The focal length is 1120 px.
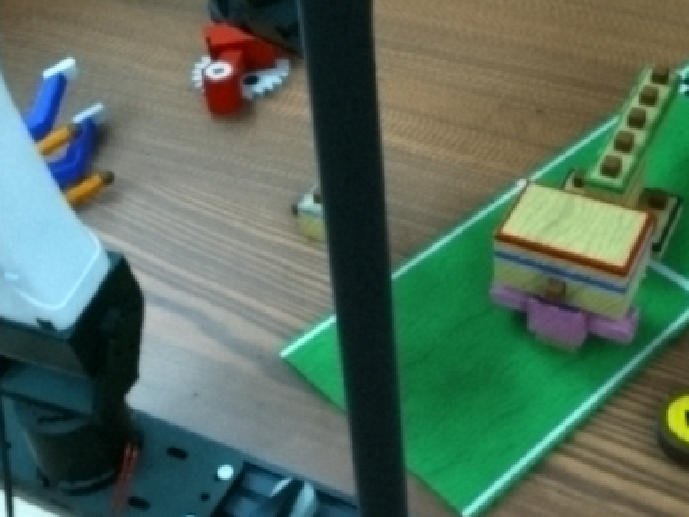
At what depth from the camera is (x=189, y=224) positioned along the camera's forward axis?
0.951 m

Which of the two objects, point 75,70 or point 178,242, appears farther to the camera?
point 75,70

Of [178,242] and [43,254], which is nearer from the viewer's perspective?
[43,254]

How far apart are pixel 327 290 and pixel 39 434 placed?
0.257 metres

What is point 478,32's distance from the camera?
111.8cm

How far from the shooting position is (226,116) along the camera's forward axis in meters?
1.055

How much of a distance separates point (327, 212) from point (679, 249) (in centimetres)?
52.0

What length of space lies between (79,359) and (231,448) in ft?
0.470

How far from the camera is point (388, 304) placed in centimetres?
45.6

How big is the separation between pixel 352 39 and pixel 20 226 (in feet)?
0.958

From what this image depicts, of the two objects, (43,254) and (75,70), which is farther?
(75,70)

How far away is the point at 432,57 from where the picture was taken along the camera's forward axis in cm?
109.4

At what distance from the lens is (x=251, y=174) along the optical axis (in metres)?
0.990

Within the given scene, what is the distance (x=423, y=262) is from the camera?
886 mm

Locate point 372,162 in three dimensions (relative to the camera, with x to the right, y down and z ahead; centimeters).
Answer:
(1.0, -3.5, 40.5)

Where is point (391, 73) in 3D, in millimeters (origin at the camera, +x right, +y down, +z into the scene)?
(46, -181, 1080)

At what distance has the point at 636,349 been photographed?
80.1 cm
